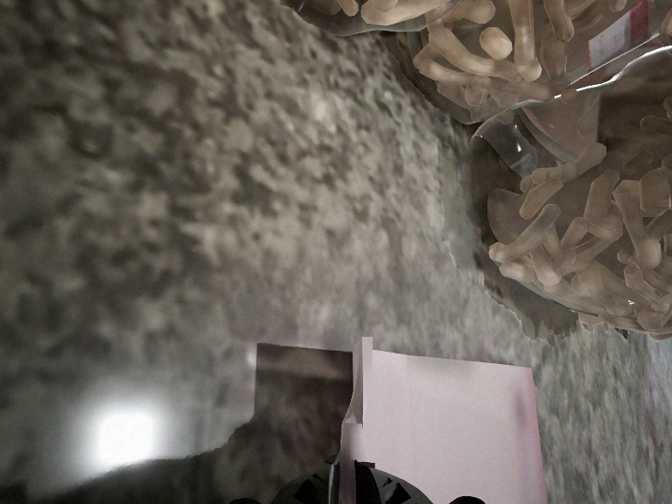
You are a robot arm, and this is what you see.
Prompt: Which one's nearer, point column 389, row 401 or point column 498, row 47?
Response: point column 389, row 401

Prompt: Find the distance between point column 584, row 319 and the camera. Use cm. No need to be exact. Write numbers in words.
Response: forty-one centimetres

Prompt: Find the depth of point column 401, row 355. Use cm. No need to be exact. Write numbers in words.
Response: twenty-eight centimetres

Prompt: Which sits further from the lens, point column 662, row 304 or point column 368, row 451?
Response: point column 662, row 304

